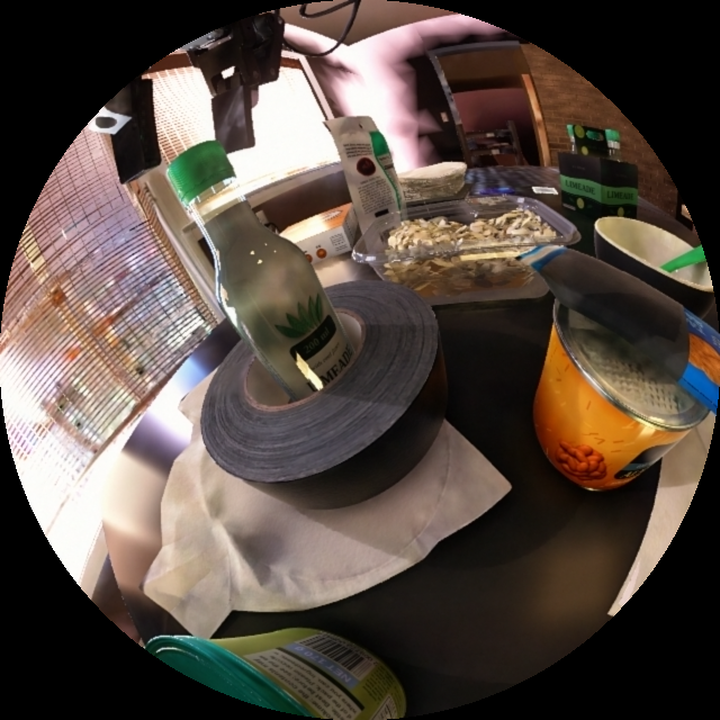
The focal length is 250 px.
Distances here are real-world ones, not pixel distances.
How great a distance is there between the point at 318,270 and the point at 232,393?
0.965 feet

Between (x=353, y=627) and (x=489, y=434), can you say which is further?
(x=489, y=434)

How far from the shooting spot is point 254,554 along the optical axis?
0.10m

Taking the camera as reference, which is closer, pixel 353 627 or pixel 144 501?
pixel 353 627

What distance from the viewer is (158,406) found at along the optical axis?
27.6cm

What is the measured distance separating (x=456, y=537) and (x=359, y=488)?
0.166ft

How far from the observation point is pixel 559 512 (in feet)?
0.23

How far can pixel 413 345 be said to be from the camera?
0.364 ft

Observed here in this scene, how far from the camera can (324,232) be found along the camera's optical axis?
0.37 m

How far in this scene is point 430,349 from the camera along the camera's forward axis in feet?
0.35

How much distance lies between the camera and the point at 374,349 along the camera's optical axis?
11.9 centimetres

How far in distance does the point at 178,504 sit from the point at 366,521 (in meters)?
0.14

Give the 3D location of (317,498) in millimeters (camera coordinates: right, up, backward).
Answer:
(-19, -62, -99)

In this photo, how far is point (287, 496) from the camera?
98 mm

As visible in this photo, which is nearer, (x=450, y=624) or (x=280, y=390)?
(x=450, y=624)

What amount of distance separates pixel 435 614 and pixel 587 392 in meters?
0.10

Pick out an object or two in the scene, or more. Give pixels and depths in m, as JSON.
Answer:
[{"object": "white green food pouch", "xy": [356, 143], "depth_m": 0.233}, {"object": "white crumpled paper", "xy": [344, 552], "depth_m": 0.094}, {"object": "gray tape roll", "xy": [354, 449], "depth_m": 0.084}, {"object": "bottle", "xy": [300, 357], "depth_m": 0.108}]

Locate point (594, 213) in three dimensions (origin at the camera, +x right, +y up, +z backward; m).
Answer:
(0.382, 0.239, -0.222)
